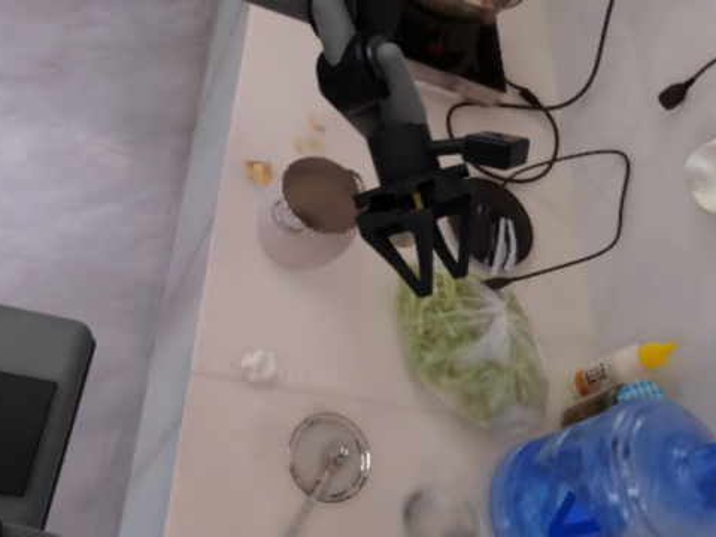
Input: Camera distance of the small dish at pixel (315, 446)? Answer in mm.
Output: 778
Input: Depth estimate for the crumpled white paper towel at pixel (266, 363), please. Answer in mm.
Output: 770
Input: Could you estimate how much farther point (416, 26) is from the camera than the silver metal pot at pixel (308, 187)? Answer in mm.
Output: 219
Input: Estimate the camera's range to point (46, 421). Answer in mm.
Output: 1217
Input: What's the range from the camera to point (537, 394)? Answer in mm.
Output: 915
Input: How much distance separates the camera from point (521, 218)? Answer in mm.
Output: 1067
